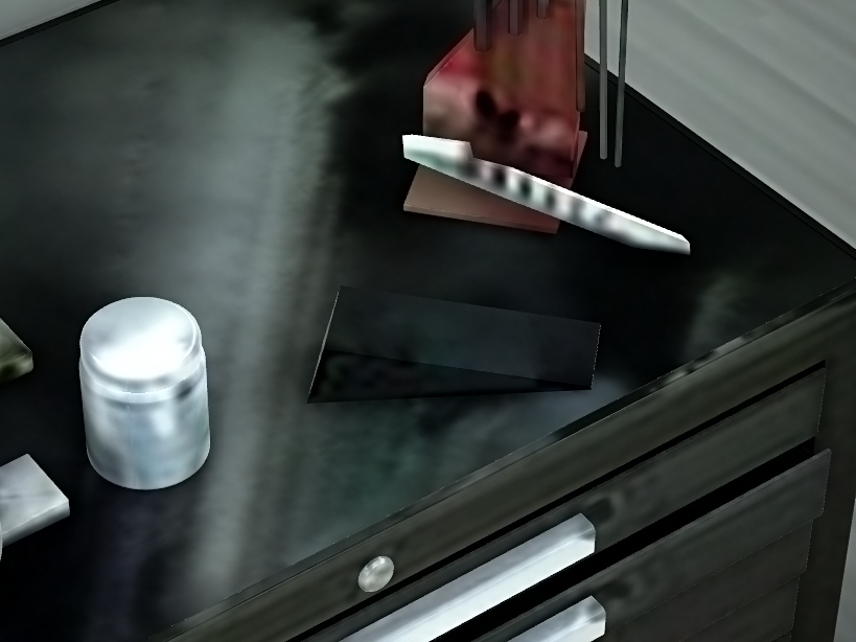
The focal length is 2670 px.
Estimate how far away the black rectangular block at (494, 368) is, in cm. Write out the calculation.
Physical size ≈ 14.1 cm
Edges: (322, 344), (592, 382)
Size in pixels = √((592 − 322)² + (382 − 344)²) = 273 px
Depth = focal length × physical size / size in pixels = 2670 × 14.1 / 273 = 137.9 cm
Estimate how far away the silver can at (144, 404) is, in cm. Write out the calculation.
Physical size ≈ 9.4 cm
Edges: (138, 296), (149, 489)
Size in pixels = √((149 − 138)² + (489 − 296)²) = 193 px
Depth = focal length × physical size / size in pixels = 2670 × 9.4 / 193 = 130.0 cm
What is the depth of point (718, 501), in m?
1.475
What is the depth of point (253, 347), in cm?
138.3
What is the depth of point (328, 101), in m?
1.549
